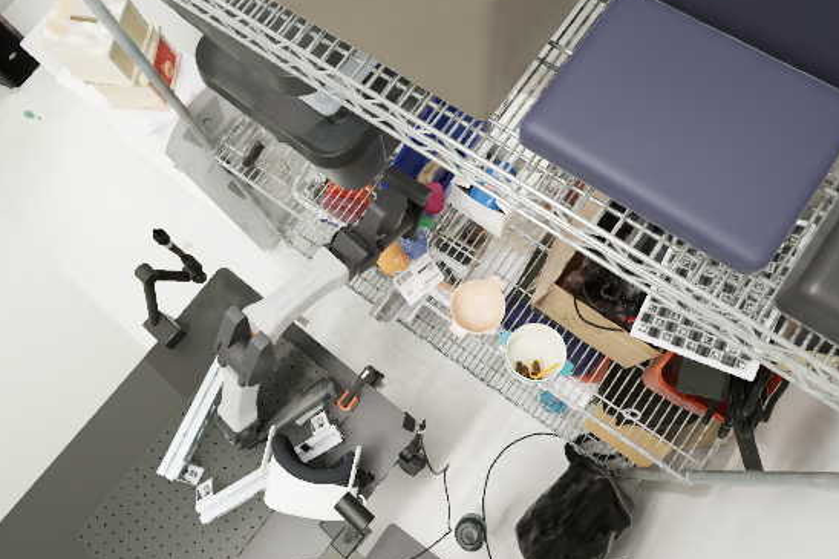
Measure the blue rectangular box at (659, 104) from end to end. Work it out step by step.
Real span ≈ 23.5 cm
Endpoints: (572, 53), (814, 196)
Apparent span = √((814 - 572)² + (196 - 53)²) = 281 px
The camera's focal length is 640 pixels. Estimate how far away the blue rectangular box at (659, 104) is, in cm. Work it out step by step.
Distance from the camera = focal length · real span / apparent span = 640 · 23.5 / 281 = 53.5 cm
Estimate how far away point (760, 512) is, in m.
1.13
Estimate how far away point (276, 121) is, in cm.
128.8
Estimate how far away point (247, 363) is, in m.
1.04
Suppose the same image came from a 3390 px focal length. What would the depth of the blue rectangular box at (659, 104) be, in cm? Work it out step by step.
Distance from the camera = focal length · real span / apparent span = 3390 · 23.5 / 281 = 283.5 cm
